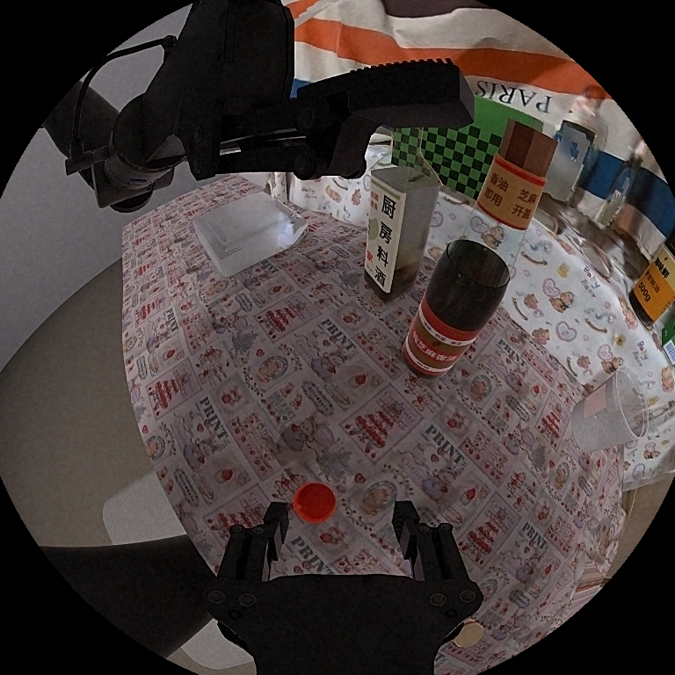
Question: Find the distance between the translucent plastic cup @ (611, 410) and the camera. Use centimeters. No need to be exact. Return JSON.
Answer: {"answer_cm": 16}

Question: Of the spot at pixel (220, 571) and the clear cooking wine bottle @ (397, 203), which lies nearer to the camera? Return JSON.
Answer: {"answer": "spot at pixel (220, 571)"}

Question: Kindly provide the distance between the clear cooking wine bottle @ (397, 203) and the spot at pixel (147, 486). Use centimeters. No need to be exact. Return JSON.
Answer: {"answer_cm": 66}

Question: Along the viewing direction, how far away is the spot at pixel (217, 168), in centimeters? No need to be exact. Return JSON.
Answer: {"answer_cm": 6}

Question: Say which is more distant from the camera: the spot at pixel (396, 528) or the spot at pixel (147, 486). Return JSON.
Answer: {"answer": "spot at pixel (147, 486)"}

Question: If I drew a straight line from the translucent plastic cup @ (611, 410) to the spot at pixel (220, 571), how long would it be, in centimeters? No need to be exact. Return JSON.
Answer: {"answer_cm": 38}

